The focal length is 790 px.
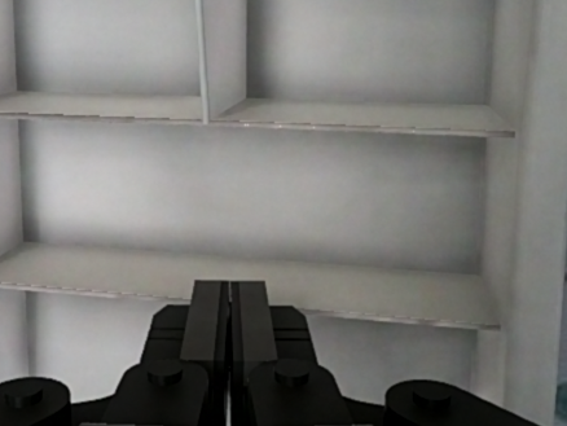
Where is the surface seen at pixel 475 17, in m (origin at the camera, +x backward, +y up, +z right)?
(-0.173, 0.043, 0.042)

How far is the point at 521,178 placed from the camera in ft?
0.461

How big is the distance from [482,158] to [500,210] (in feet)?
0.078

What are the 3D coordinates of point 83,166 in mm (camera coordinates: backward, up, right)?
(-197, 12, -51)

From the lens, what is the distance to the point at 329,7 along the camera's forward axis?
0.582 ft

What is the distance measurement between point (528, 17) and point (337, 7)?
0.055 meters

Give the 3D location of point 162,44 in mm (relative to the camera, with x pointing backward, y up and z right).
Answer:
(-186, 41, -29)

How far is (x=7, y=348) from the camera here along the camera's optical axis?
0.661 ft

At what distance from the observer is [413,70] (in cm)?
17.8

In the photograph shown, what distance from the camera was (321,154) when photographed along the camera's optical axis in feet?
0.612

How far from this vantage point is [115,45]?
7.39 inches

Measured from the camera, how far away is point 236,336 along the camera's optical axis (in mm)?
128

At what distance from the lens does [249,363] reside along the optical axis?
119 millimetres

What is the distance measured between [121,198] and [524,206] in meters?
0.100

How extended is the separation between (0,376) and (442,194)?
11.7 cm

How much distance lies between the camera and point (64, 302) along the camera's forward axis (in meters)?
0.208
